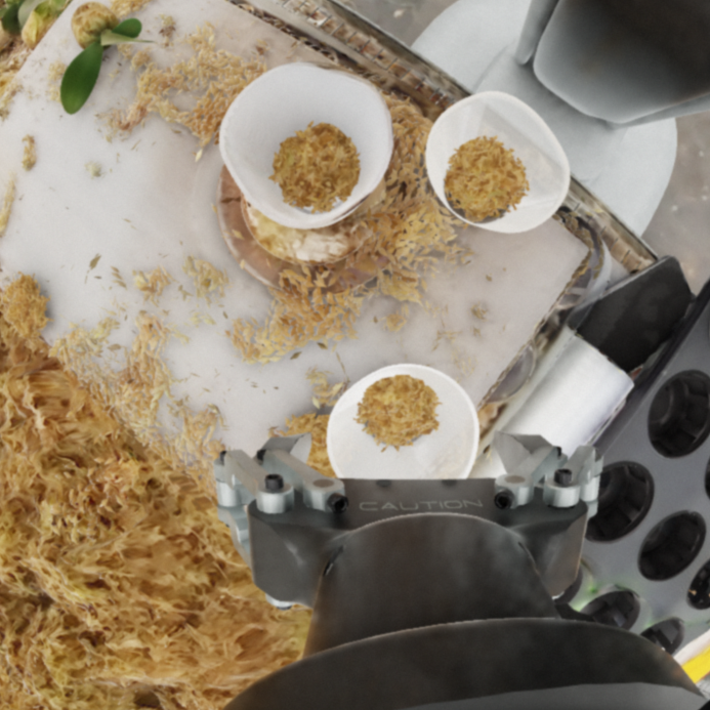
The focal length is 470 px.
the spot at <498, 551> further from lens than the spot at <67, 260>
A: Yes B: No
B
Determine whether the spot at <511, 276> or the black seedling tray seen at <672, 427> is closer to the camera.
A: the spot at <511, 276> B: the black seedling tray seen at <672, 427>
A
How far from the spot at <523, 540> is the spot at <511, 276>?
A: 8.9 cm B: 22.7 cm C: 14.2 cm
B
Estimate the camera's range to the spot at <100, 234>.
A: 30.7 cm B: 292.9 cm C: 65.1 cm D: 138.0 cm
A
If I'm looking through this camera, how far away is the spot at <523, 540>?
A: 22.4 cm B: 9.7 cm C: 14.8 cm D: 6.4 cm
B
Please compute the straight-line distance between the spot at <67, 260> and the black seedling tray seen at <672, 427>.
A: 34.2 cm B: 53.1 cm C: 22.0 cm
B
